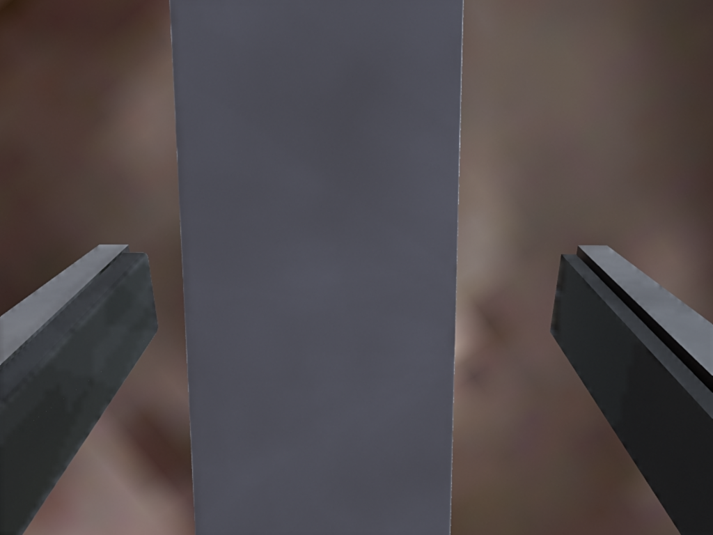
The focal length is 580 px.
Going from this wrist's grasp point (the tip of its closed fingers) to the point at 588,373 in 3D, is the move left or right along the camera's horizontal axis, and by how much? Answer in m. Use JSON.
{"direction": "right", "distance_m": 0.029}

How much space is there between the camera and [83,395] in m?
0.06

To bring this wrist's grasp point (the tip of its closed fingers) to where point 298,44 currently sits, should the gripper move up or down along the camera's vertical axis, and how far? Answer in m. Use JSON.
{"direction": "up", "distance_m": 0.032}

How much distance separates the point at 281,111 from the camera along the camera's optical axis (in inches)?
2.97

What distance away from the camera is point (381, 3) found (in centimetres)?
7.4

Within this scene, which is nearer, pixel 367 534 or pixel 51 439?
pixel 51 439

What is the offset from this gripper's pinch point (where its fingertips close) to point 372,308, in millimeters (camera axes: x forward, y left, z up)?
(-2, -3, -2)

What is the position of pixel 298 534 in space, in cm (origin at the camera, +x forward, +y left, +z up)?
(8.5, 0.9, -3.9)

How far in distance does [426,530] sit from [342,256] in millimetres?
42

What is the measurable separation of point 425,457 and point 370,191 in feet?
0.13

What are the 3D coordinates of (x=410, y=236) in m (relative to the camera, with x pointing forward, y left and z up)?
(0.078, -0.007, 0.004)

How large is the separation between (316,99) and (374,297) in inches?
1.09

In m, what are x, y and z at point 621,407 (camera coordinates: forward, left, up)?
(0.061, -0.028, -0.015)

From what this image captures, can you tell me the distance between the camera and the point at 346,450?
0.08 meters

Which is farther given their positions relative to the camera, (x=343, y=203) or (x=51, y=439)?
(x=343, y=203)

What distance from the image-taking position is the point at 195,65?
7.5 cm

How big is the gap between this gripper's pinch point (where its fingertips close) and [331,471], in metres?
0.03

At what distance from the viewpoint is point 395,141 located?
0.250 feet

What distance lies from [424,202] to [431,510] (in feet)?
0.15

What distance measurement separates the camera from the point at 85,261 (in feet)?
0.24

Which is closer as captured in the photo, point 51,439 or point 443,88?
point 51,439

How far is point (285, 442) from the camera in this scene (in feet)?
0.27

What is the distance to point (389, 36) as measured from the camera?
2.92 inches

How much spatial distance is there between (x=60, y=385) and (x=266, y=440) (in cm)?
3.4

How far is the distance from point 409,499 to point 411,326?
0.085ft
